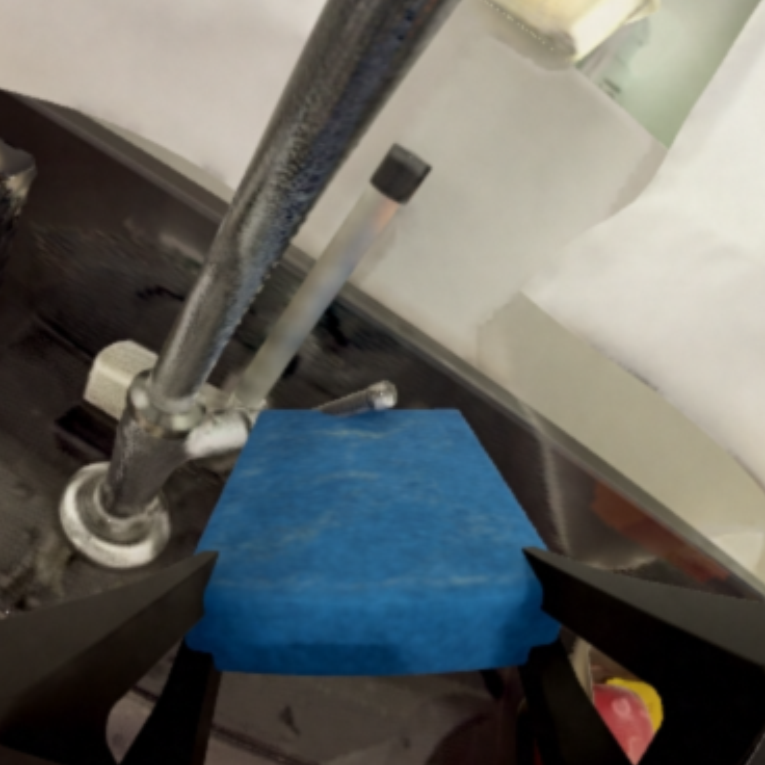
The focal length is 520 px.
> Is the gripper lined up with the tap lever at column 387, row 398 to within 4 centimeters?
yes
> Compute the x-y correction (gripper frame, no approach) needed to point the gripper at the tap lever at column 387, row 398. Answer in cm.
0.8 centimeters to the right, 2.0 centimeters up
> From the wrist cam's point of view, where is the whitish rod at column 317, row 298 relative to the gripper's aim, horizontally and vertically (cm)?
1.5 centimeters to the left, 4.8 centimeters up
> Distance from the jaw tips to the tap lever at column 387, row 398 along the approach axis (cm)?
6.5 centimeters
